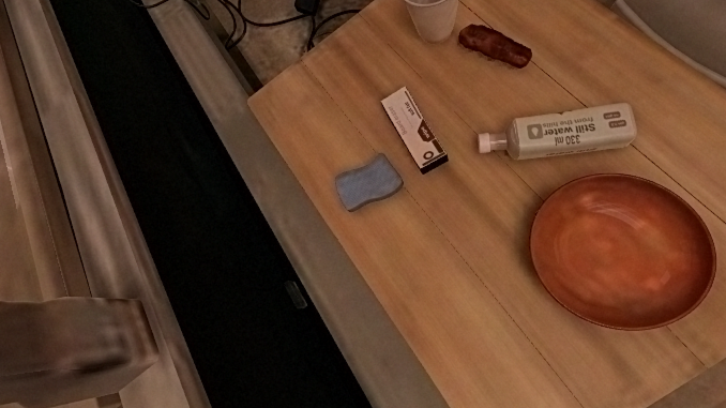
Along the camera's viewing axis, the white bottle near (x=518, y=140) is 56 cm out.
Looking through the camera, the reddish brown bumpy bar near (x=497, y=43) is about 63 cm away.
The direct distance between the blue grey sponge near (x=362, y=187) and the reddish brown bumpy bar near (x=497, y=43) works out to 34 cm.
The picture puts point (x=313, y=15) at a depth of 139 cm.
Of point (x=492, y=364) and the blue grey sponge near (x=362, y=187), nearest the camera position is point (x=492, y=364).
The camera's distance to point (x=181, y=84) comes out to 96 cm.
